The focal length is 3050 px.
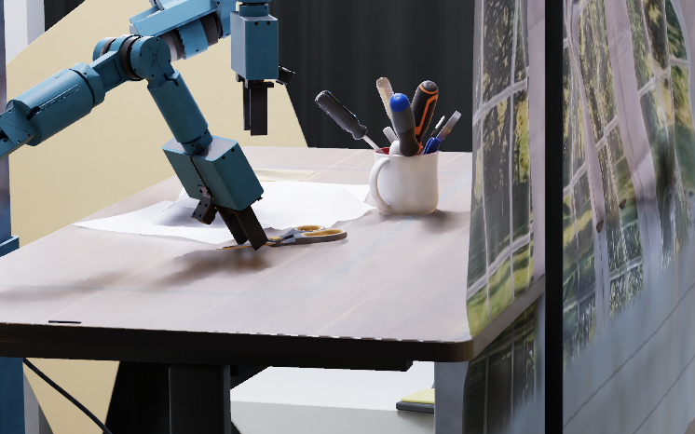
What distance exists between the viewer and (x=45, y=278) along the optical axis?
397.8 centimetres

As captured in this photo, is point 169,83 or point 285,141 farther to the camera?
point 285,141

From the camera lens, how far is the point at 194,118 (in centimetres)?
406.2

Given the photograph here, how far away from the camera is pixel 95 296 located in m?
3.849

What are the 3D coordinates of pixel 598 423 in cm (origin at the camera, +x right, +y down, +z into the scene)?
(35.7, 29.4, 434.0)

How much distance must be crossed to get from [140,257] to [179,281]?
0.620ft

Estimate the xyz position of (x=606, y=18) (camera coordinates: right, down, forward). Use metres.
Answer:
(0.389, -0.298, 4.570)

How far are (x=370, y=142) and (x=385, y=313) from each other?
0.743m

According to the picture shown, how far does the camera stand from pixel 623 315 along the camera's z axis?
4.489m

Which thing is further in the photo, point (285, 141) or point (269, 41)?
point (285, 141)

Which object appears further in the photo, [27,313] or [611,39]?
[611,39]

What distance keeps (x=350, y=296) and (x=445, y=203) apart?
0.726 meters

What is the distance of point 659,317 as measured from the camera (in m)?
4.751

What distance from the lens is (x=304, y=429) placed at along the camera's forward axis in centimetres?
580.6

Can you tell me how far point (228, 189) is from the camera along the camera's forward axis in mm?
4057

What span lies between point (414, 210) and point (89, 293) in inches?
27.62

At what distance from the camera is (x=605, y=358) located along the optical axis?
4371 millimetres
